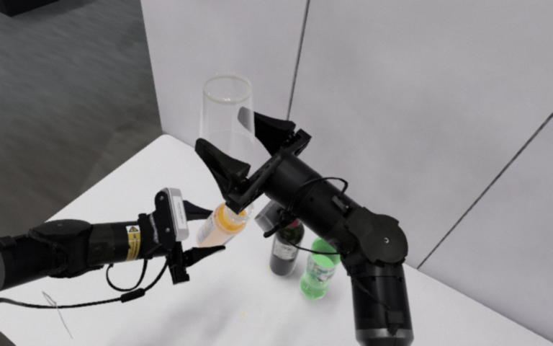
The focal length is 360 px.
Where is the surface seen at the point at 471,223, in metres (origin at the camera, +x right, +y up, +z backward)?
(0.377, -0.098, -0.702)

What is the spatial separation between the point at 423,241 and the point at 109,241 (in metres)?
0.63

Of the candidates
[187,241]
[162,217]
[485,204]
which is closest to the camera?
[162,217]

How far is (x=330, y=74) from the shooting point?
0.67 m

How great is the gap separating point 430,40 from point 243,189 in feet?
1.22

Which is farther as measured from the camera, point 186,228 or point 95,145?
point 95,145

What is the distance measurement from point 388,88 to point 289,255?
377 millimetres

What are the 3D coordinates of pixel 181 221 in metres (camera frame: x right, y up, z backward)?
(-0.128, -0.066, -0.490)

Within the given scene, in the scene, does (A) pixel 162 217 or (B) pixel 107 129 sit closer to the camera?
(A) pixel 162 217

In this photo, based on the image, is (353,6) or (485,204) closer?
(353,6)

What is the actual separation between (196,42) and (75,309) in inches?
24.01

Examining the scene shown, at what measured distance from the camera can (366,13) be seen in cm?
56.8

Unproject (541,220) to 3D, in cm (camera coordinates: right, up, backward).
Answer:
(45.6, -8.1, -62.2)

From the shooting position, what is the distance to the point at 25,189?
1.80m

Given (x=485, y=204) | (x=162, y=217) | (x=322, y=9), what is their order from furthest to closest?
(x=485, y=204) > (x=322, y=9) > (x=162, y=217)

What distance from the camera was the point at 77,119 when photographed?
2.18 meters

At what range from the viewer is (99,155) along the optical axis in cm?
200.4

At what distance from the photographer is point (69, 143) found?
2.04 m

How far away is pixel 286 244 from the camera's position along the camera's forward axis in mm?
716

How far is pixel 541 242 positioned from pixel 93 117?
2.27m

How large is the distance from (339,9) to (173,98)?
54.3cm

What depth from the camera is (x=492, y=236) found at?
69.4 cm

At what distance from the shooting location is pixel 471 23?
499 mm
